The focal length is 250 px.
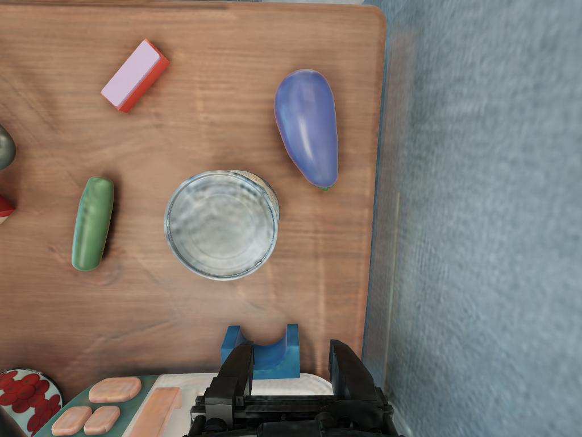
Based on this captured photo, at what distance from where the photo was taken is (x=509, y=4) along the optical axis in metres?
0.130

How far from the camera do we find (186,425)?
0.179m

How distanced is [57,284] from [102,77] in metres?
0.166

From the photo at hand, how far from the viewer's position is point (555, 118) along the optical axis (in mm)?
117

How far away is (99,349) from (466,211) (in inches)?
12.18

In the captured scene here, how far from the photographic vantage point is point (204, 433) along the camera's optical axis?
11.5 cm

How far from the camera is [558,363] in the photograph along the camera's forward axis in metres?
0.125

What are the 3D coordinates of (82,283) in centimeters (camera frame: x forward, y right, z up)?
(20.8, -17.1, -5.4)

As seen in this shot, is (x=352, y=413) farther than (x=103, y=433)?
No

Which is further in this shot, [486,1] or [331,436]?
[486,1]

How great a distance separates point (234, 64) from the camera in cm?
17.7

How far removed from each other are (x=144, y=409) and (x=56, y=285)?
0.125 m

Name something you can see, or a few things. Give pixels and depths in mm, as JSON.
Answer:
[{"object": "short can", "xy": [240, 215], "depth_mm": 147}, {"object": "blue arch block", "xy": [270, 361], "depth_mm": 203}, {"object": "purple eggplant", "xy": [304, 117], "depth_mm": 148}, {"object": "green cucumber", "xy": [82, 248], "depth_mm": 182}]

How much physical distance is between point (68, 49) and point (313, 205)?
20.2 cm

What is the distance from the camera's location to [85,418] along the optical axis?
17.8 cm

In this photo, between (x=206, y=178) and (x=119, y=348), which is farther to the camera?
(x=119, y=348)

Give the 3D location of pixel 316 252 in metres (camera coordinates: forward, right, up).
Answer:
(0.207, 0.021, -0.028)

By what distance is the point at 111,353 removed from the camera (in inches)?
8.72
